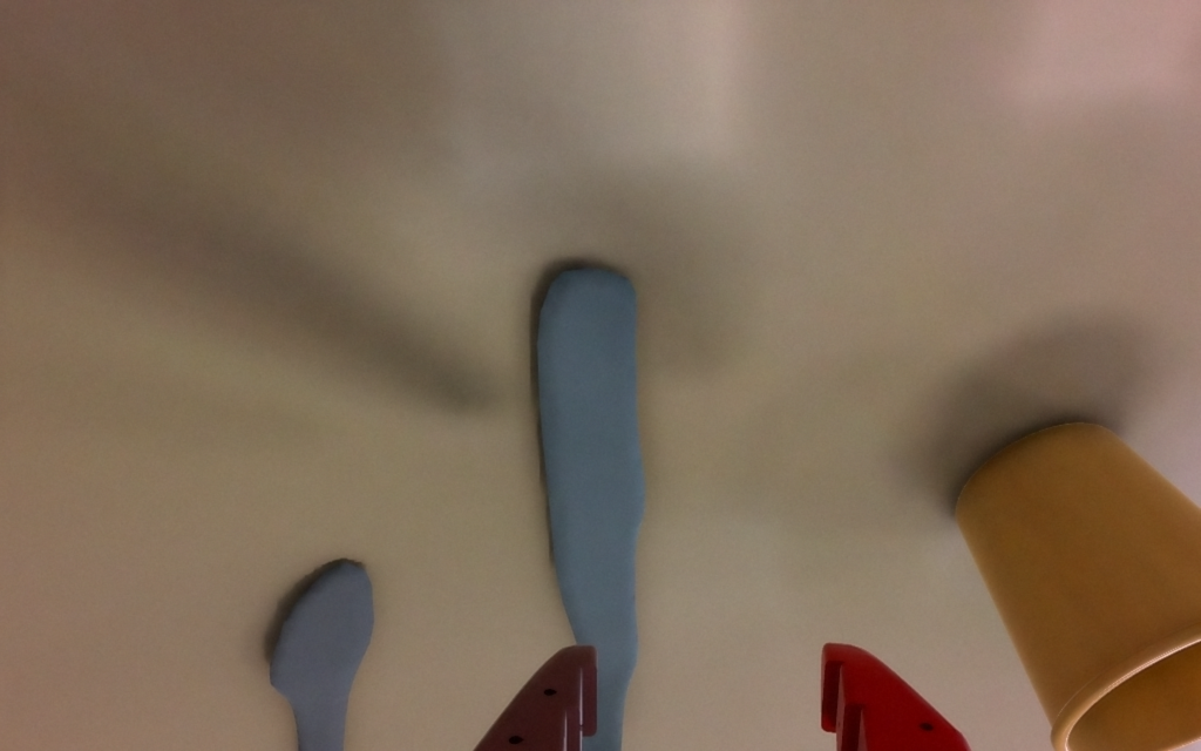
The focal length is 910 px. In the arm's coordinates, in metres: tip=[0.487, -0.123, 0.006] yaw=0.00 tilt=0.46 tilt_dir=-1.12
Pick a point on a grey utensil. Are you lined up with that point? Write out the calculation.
Grey utensil: pixel (585, 325)
Going straight down, the gripper lands at: (634, 481)
Gap right in the image ≈ -0.008 m
Gap up in the image ≈ 0.035 m
Image right, in the arm's axes = (cos(yaw), sin(yaw)) = (cos(0.00), sin(0.00)) = (1.000, 0.000)
Image up, in the arm's axes = (-sin(yaw), cos(yaw)) = (0.000, 1.000)
Move = gap right × image right + gap up × image up = -0.008 × (1.000, 0.000) + 0.035 × (0.000, 1.000) = (-0.008, 0.035) m
Goal = tip + move = (0.487, -0.123) + (-0.008, 0.035) = (0.479, -0.088) m
Length of the move = √((-0.008)² + 0.035²) = 0.036 m
Lined up (within 0.02 m)? 0.036 ≥ 0.02, so no
